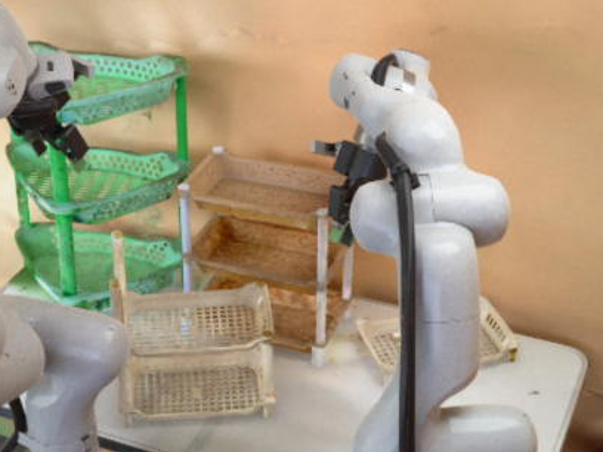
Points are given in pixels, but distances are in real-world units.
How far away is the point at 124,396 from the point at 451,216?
80.5 cm

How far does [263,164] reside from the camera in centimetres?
246.4

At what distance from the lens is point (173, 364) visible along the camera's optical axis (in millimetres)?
2417

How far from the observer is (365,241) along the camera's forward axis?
174.4 centimetres

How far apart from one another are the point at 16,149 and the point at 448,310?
1.213m

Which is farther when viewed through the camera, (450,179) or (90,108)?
(90,108)

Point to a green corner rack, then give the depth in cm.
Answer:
[170, 67], 240.7 cm

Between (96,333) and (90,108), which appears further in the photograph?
(90,108)

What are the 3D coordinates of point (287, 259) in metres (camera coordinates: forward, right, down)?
(2.501, -0.028, 0.066)

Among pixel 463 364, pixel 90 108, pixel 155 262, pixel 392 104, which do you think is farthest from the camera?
pixel 155 262

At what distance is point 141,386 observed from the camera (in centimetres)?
237.8

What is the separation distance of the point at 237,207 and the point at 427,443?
769 millimetres

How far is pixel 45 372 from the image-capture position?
1.924 metres

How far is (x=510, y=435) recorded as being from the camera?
1.708 m

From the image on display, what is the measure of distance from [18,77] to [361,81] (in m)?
0.533

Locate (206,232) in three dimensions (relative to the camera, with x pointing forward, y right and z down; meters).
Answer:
(2.500, -0.191, 0.013)

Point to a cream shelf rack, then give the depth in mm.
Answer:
(257,359), 2415 mm

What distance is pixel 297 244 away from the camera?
2.521 meters

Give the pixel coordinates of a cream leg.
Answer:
(118, 240)

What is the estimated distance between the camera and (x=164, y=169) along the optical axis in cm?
254.2
